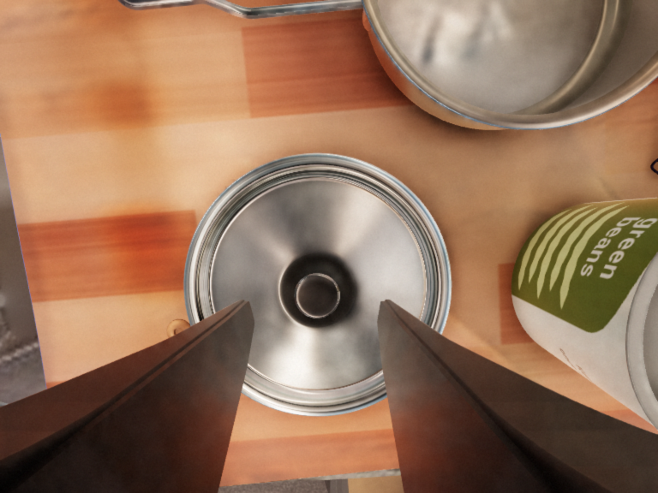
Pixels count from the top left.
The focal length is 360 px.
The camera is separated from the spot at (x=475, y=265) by 12.9 cm.
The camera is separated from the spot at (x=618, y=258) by 8.5 cm.
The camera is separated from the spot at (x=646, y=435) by 3.4 cm.
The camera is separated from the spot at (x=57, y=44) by 12.1 cm.
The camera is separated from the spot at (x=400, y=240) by 12.7 cm.
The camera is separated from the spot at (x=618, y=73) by 10.7 cm.
